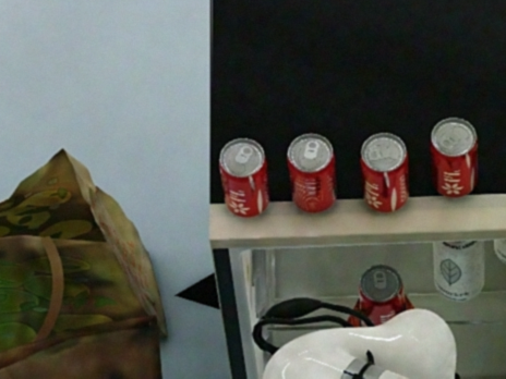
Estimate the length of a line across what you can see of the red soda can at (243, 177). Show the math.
Real size ≈ 5.7 cm
Opposite edges: (221, 181), (268, 174)
Size in the image = sqrt((268 - 221)^2 + (181 - 174)^2) = 48 px
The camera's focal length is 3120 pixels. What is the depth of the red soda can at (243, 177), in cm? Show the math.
Distance = focal length * real size / size in the image = 3120 * 5.7 / 48 = 370.5 cm
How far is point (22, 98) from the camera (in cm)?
486.4
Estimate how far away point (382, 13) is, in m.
3.906
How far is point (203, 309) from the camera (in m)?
4.633
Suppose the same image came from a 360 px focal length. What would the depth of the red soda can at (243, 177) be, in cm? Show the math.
Distance = focal length * real size / size in the image = 360 * 5.7 / 48 = 42.8 cm
